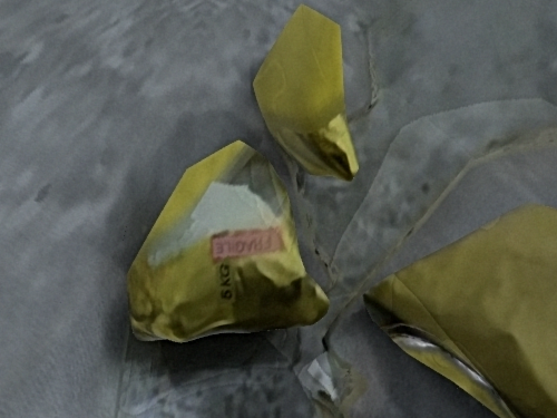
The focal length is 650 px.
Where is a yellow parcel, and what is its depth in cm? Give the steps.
Location: (247, 272)
Edges: (127, 289), (294, 224)
Apparent span = sqrt((294 - 127)^2 + (289 - 224)^2) = 179 px
Real span ≈ 18.7 cm
Distance from the camera = focal length * real span / apparent span = 650 * 18.7 / 179 = 67.9 cm
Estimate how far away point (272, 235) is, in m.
0.674
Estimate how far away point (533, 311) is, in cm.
58.1
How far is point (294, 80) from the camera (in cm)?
77.2
